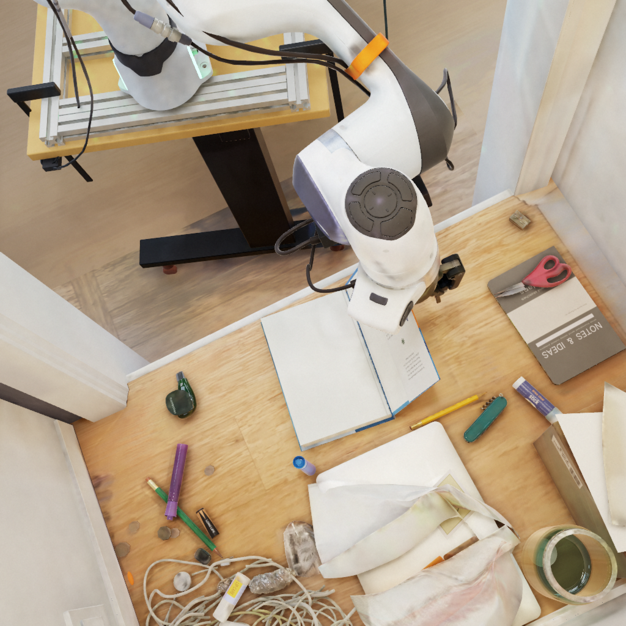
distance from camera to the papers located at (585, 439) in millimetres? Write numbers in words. Eight hundred ninety-four millimetres.
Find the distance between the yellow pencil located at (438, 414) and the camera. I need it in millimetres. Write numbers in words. One thousand one hundred five millimetres.
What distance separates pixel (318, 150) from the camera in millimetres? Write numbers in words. Seven hundred twenty-three millimetres.
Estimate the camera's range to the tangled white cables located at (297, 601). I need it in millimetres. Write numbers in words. One thousand nineteen millimetres.
